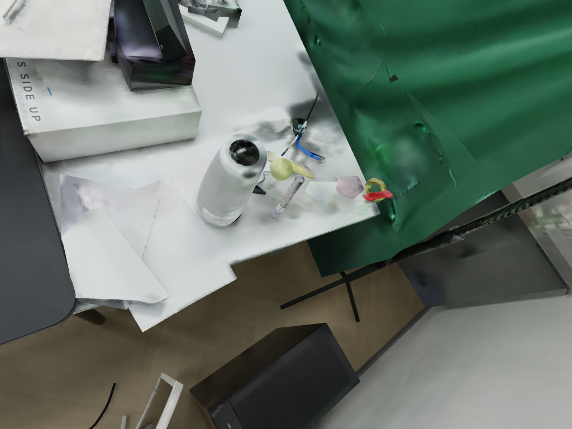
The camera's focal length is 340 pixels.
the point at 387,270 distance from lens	178.6 cm
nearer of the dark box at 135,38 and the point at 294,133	the dark box at 135,38
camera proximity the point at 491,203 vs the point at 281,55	the point at 281,55
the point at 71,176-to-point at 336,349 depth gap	33.8 cm
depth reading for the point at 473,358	113.1 cm
